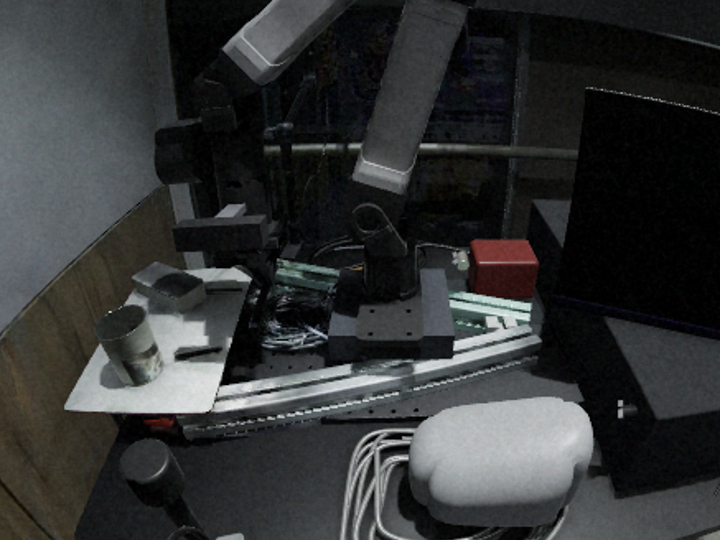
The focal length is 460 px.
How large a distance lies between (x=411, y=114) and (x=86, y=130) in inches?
32.17

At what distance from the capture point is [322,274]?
2.288 feet

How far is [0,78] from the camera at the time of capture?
59.1cm

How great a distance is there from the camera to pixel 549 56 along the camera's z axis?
4.109 ft

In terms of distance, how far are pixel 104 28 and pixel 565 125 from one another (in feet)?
4.518

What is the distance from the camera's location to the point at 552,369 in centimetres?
53.7

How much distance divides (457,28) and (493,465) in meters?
0.373

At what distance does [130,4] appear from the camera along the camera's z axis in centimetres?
95.2

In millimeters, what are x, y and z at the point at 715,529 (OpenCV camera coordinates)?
(363, 274, 322)

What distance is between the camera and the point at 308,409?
0.488 m

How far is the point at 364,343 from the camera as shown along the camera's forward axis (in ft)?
1.538

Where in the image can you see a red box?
(511, 279)

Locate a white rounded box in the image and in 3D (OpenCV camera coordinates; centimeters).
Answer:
[518, 470], at (12.2, 15.7, 32.2)

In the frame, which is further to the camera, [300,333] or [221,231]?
[300,333]

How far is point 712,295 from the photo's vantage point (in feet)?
1.225

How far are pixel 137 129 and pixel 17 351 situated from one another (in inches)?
25.97

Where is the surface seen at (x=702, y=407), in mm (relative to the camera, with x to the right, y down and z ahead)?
(306, 126, 321)

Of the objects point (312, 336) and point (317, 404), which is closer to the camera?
point (317, 404)

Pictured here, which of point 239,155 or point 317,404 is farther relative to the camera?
point 317,404
